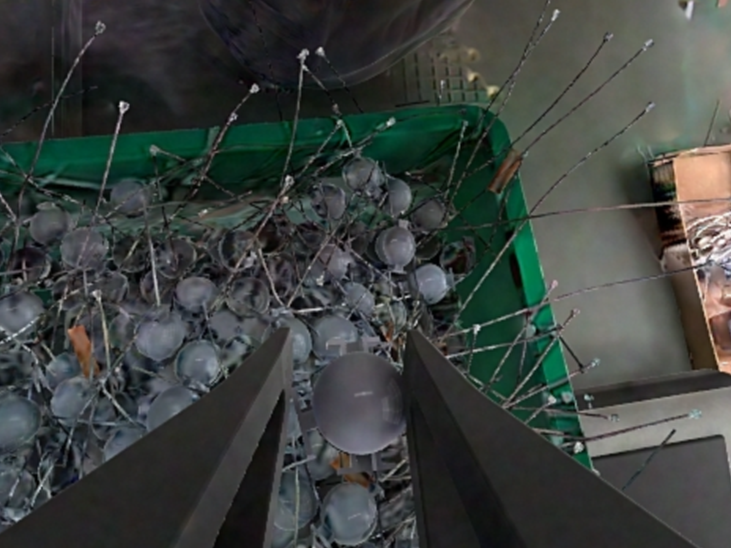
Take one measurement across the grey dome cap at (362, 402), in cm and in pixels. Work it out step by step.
Actual span ≈ 2.7 cm
Edge pixels: (296, 415), (404, 394)
Apparent span = √((404 - 296)² + (415 - 394)²) = 110 px
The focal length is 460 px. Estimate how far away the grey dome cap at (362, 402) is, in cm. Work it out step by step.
Distance = focal length × actual span / apparent span = 460 × 2.7 / 110 = 11.3 cm
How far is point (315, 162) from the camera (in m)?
0.300
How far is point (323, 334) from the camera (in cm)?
22.9
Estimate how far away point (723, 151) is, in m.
0.878
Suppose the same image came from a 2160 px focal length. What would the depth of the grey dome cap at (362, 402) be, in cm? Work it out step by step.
Distance = focal length × actual span / apparent span = 2160 × 2.7 / 110 = 53.0 cm
